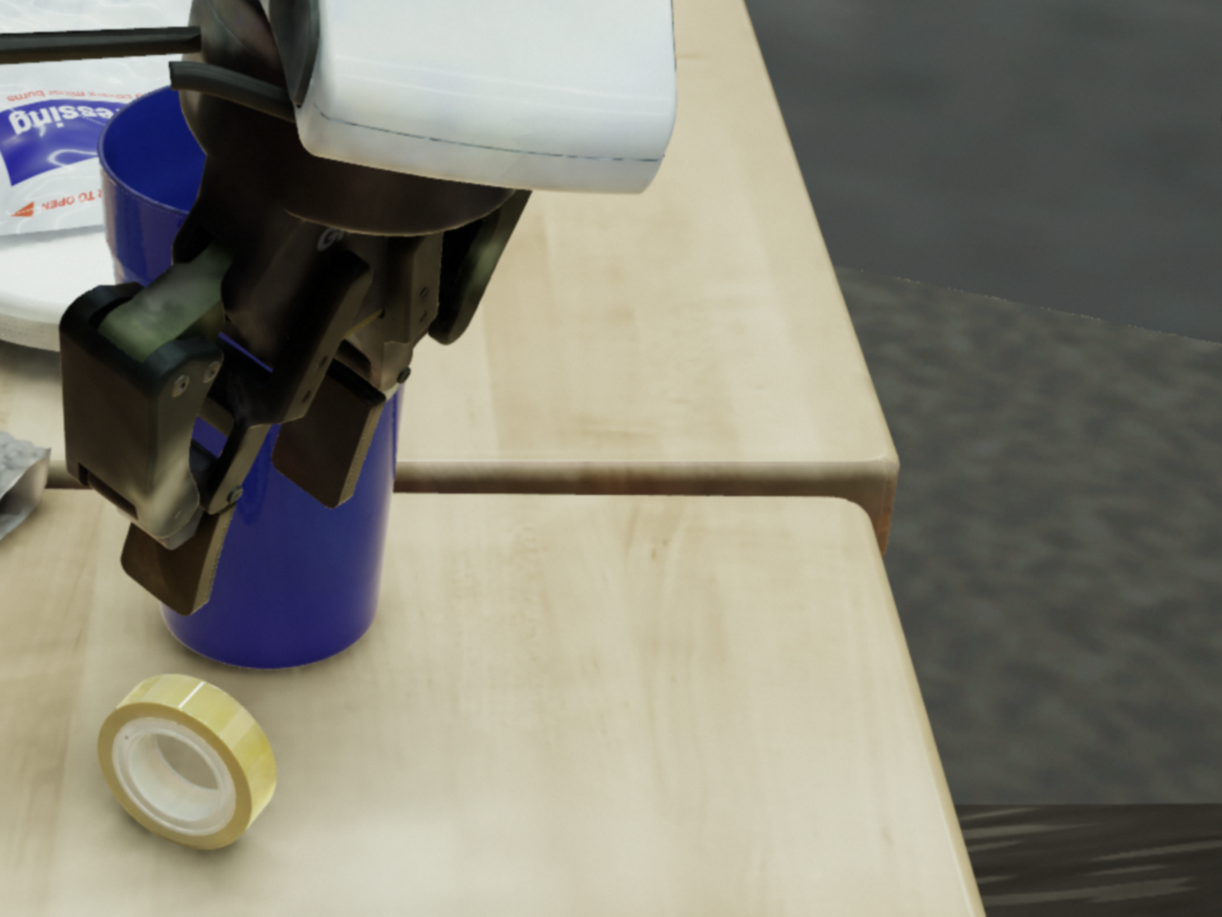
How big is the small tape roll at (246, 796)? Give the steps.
Physical size ≈ 4.5 cm
Edges: (121, 700), (253, 822)
Size in the image = sqrt((253 - 121)^2 + (822 - 700)^2) = 180 px
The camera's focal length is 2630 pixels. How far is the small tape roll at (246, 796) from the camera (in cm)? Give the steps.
Distance from the camera = focal length * physical size / size in the image = 2630 * 4.5 / 180 = 65.8 cm
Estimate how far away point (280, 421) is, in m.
0.555
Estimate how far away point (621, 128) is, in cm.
44.4
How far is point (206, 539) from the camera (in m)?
0.583
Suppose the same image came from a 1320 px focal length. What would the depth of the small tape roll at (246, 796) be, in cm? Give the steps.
Distance from the camera = focal length * physical size / size in the image = 1320 * 4.5 / 180 = 33.0 cm
